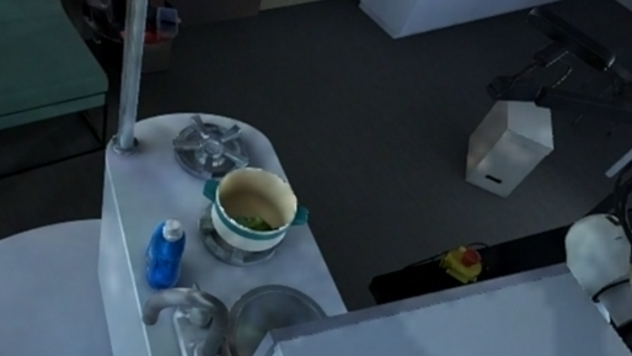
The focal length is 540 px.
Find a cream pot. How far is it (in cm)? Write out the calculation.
Pixel: (230, 202)
Edges: (242, 167), (271, 247)
Span in the image = √((271 − 242)² + (247 − 167)²) = 85 px
Actual span ≈ 13.2 cm
Depth = focal length × actual span ÷ span in the image = 540 × 13.2 ÷ 85 = 83.9 cm
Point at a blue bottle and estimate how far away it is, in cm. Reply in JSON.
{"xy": [161, 249], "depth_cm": 69.9}
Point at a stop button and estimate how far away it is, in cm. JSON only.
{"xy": [465, 266], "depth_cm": 128.7}
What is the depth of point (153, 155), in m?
0.919
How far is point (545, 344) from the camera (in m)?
0.404
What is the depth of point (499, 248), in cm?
143.8
